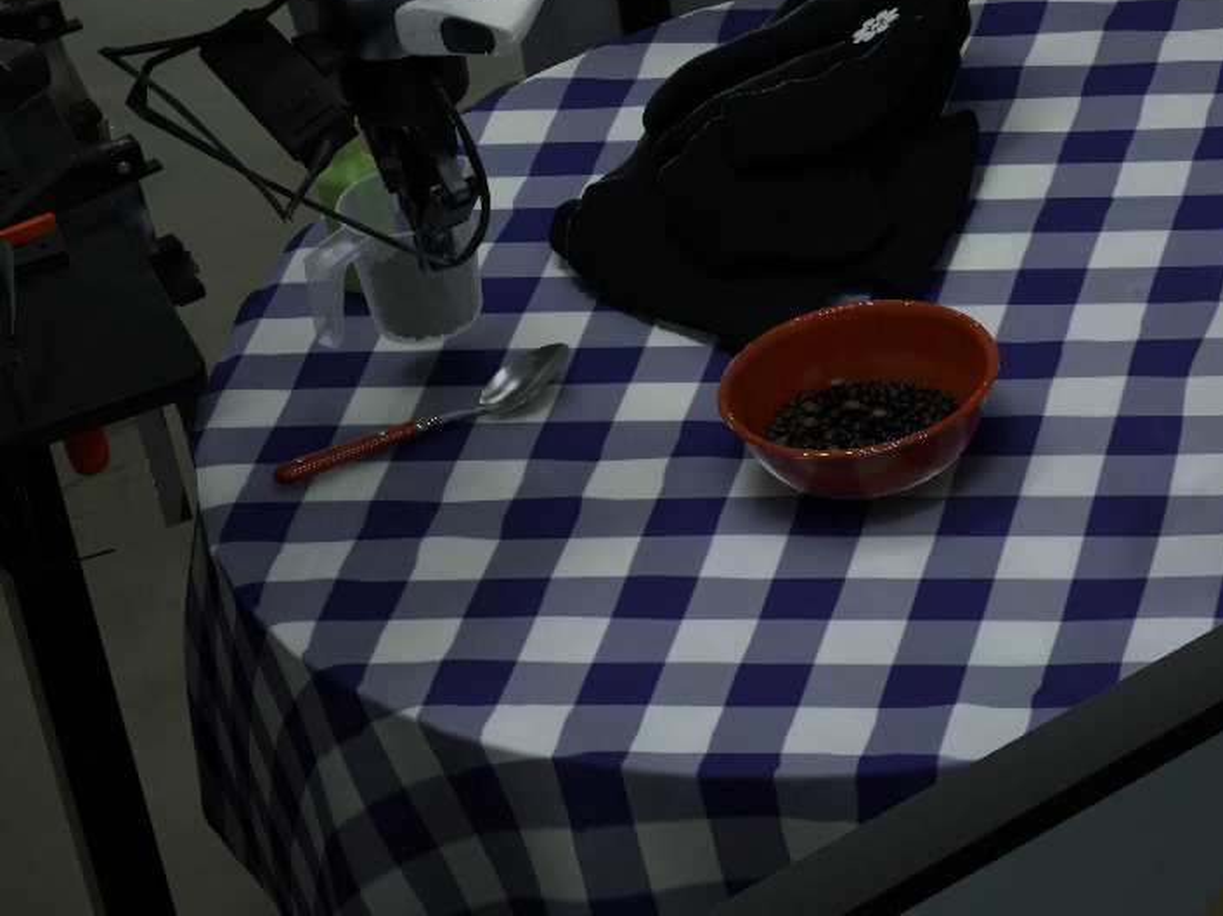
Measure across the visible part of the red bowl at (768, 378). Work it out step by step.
Real span ~ 15.9 cm
Opposite edges: (717, 399), (985, 399)
Span in pixels = 985 - 717 = 268 px
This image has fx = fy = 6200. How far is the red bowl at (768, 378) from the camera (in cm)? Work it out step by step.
Distance = focal length * real span / span in pixels = 6200 * 15.9 / 268 = 367.8 cm
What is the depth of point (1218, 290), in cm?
369.7
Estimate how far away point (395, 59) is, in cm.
355.4
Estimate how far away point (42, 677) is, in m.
3.904
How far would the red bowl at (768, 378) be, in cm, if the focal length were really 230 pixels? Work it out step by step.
Distance = focal length * real span / span in pixels = 230 * 15.9 / 268 = 13.6 cm
